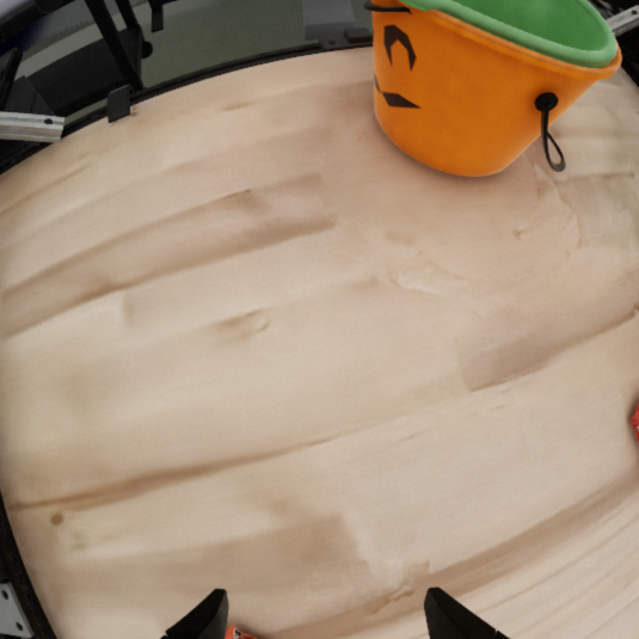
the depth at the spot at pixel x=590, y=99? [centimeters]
30.8 cm or so.

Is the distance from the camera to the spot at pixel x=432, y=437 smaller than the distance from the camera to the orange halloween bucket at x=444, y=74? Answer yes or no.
No

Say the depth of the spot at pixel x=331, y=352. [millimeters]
Somewhere near 233 mm.

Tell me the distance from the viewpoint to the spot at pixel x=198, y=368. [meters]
The spot at pixel x=198, y=368 sits about 0.230 m away.

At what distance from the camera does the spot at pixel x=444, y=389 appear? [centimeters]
Depth: 22.8 cm.

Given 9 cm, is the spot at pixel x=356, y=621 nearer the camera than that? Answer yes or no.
No

